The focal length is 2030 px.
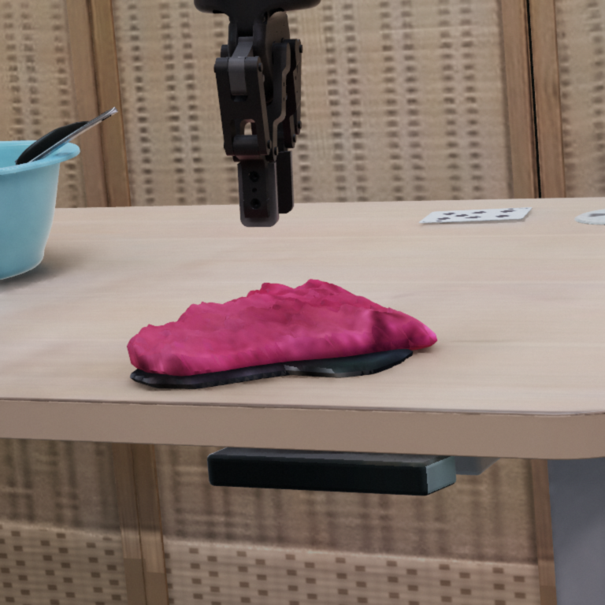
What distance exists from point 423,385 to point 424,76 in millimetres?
1074

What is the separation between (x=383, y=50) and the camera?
7.109 feet

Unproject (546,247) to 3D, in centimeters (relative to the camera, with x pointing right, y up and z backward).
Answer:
(18.3, 4.1, -151.9)

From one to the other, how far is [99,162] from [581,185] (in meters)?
0.581

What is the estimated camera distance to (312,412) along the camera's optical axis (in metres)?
1.095

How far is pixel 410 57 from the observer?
215.5 centimetres

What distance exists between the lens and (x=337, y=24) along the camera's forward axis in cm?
218.4

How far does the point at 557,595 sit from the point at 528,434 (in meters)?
0.392

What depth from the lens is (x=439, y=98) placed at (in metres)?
2.150

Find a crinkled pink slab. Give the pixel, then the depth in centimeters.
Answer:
[271, 326], 118.7 centimeters

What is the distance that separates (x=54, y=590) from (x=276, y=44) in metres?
1.447

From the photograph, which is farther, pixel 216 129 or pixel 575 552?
pixel 216 129

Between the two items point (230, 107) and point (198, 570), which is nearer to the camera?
point (230, 107)

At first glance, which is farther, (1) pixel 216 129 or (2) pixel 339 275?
(1) pixel 216 129

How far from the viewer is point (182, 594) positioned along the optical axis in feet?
7.956

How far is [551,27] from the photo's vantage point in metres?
2.074

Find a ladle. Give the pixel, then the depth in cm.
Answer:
(57, 142), 158.8 cm

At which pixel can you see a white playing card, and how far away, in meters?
(504, 215), 1.675 meters

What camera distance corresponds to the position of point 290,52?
118.1cm

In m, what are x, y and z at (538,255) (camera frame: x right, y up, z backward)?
(0.173, 0.034, -1.489)
